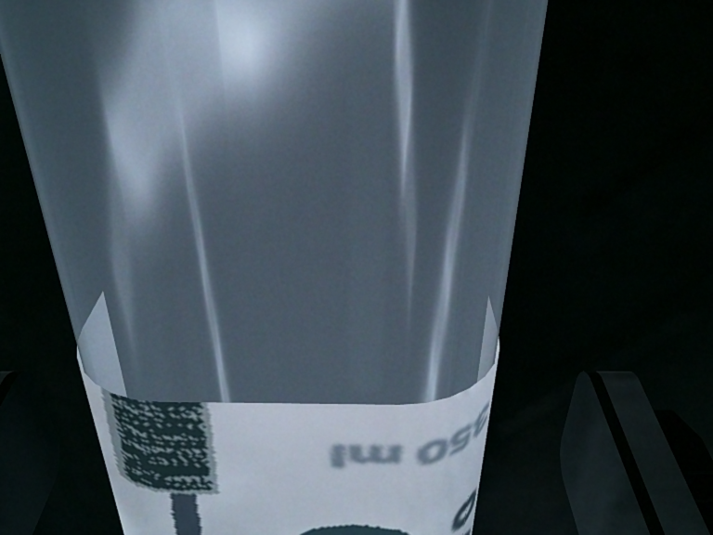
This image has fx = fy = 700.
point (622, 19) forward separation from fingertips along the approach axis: 3.1 centimeters
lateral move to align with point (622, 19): 4.8 centimeters right
